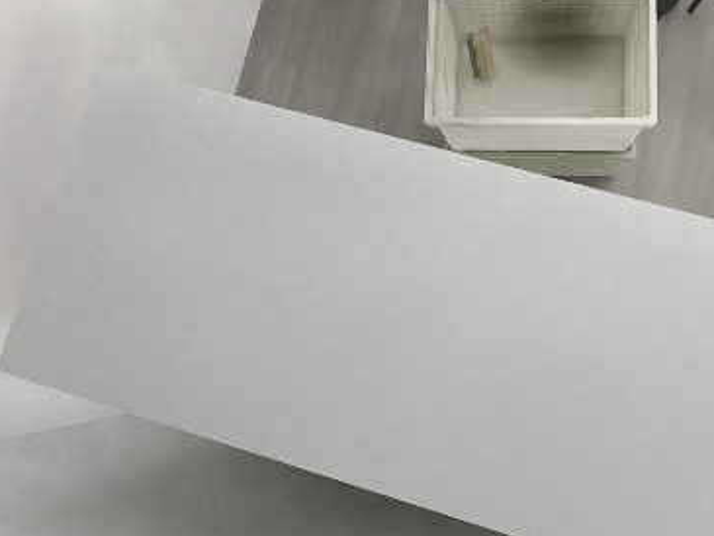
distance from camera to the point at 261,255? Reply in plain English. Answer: That's 45.9 inches.
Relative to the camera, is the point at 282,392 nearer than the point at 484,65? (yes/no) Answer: Yes
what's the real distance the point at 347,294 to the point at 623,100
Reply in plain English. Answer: Best guess: 45.3 inches.
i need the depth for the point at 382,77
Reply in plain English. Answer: About 94.0 inches from the camera.
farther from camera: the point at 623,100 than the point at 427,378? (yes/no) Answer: Yes
